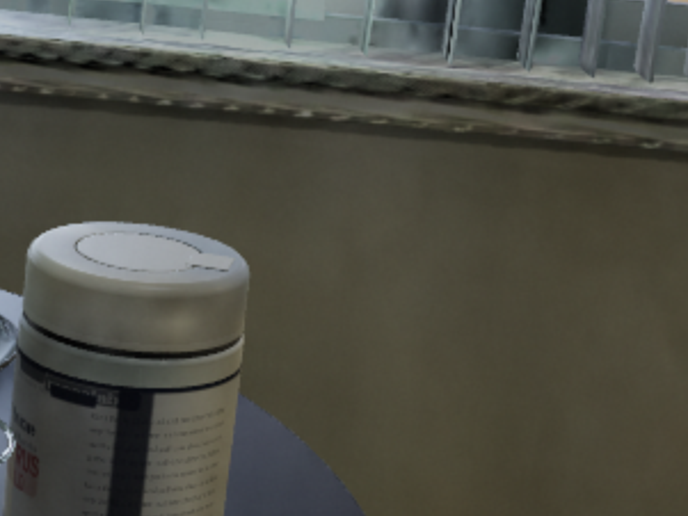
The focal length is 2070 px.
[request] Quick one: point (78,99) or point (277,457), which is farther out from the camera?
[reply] point (78,99)
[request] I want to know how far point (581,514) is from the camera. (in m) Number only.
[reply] 2.11
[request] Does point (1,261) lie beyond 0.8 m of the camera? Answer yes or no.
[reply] yes
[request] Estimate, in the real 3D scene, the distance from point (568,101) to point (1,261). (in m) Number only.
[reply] 0.55
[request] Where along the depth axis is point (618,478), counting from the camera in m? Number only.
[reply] 2.10
